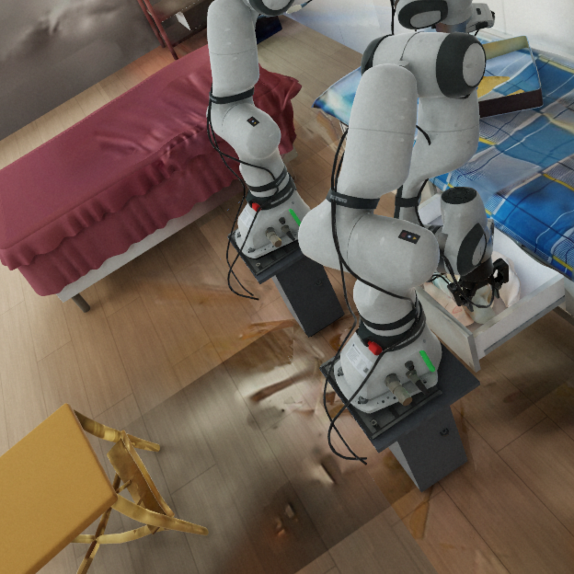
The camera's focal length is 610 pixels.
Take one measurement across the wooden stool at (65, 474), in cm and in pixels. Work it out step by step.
True size ≈ 37.9 cm
Endpoints: (47, 417), (92, 560)
Size in the image = √((92 - 47)² + (560 - 417)²) = 150 px
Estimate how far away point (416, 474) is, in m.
1.367
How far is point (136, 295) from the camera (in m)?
2.332
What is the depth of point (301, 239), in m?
1.087
